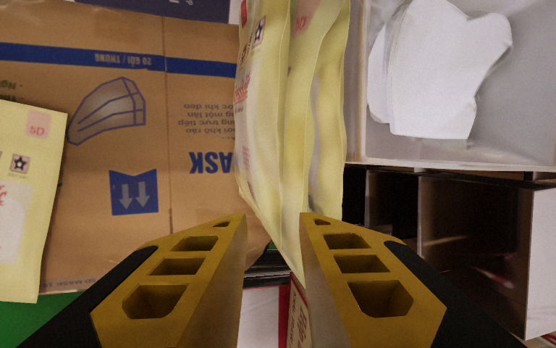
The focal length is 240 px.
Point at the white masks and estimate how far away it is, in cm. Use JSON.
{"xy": [456, 56], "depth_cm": 22.2}
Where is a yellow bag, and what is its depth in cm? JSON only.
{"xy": [263, 191], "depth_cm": 17.7}
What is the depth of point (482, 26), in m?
0.23
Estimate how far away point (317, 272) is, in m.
0.06
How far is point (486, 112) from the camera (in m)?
0.27
